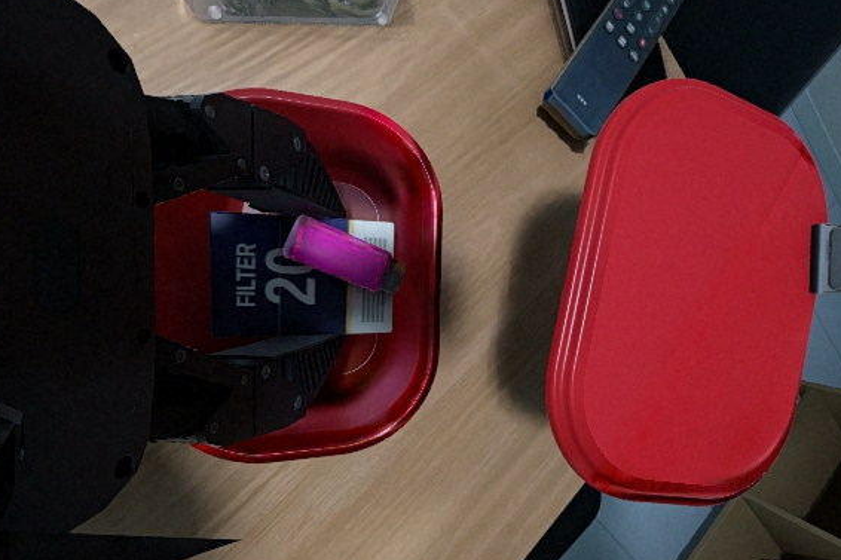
Prompt: Required end-effector translation to the black tv remote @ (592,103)?
Response: 15.2 centimeters to the right, then 11.1 centimeters up, then 6.2 centimeters forward

